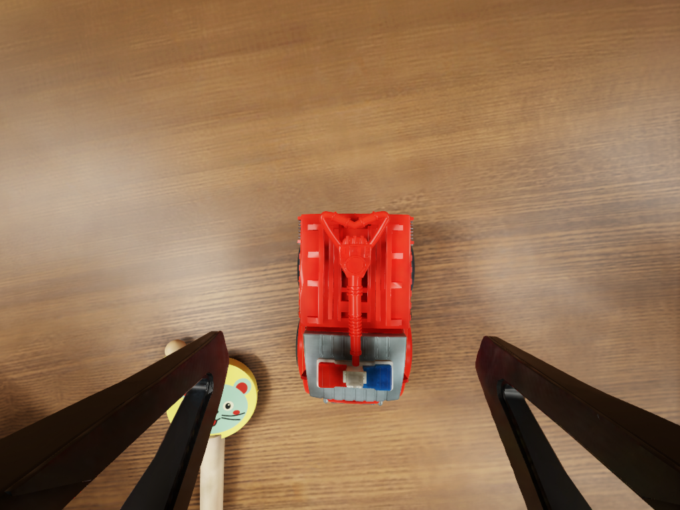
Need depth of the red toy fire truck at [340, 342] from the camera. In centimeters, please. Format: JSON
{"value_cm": 10.9}
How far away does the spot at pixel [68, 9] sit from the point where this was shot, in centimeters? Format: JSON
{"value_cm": 18.1}
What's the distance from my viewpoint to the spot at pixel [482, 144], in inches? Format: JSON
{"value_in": 6.7}
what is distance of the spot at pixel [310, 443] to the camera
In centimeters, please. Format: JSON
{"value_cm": 17.9}
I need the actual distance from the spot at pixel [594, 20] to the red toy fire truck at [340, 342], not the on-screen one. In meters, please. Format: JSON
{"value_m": 0.236}
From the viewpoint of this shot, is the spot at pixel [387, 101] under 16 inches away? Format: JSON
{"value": true}
